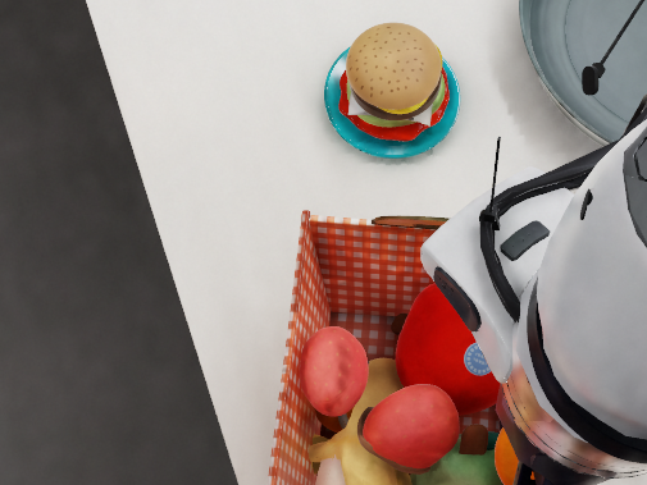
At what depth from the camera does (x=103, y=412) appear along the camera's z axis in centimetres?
148.2

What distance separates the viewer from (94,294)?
1546 millimetres

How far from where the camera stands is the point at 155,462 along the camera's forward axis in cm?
145.5

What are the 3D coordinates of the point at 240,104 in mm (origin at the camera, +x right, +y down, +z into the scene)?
(-61, -102, 796)

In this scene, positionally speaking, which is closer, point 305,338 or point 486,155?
point 305,338

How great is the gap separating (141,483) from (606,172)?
123.7 cm

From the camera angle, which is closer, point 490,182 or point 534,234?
point 534,234

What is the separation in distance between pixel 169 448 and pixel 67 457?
13.7cm

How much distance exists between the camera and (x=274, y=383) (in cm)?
71.6

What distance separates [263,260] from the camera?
0.749 m

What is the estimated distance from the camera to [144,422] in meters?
1.476

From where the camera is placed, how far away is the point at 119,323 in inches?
60.22

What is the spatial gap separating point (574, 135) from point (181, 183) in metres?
0.287

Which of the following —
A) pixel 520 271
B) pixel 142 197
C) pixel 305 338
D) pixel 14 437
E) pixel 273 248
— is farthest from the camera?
pixel 142 197

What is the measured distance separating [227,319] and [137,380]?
801 mm

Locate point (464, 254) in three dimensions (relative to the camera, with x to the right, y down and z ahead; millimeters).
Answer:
(56, 5, 431)

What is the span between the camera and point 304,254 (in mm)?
643
